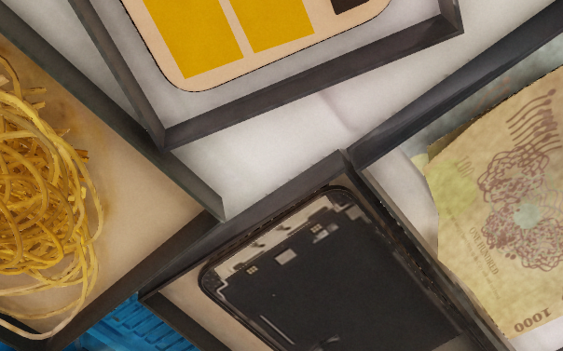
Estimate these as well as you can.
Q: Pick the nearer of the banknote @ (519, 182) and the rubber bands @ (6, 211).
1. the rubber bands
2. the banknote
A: 1.
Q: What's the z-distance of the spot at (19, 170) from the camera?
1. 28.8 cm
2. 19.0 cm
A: 2.
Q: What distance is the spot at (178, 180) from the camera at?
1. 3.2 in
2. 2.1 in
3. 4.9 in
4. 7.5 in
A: 4.
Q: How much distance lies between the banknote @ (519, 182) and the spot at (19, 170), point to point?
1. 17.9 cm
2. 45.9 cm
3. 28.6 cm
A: 1.
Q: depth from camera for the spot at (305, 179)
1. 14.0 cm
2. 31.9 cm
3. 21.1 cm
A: 3.
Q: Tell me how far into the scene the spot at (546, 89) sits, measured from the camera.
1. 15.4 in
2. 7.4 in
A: 2.
